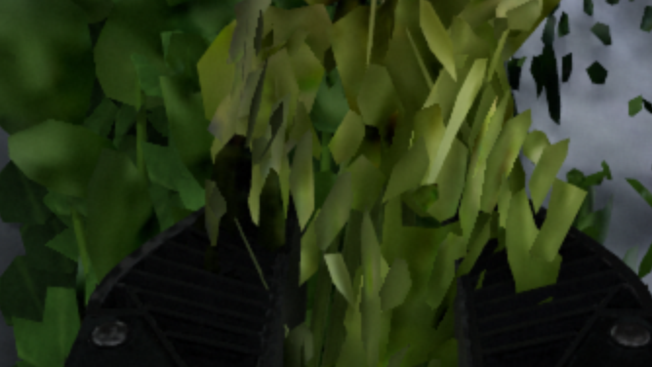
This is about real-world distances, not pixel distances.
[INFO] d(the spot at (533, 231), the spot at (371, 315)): 0.024 meters
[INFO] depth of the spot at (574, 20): 0.246 meters
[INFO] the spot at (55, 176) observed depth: 0.244 meters
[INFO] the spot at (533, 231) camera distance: 0.135 meters
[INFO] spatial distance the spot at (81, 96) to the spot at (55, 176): 0.022 meters
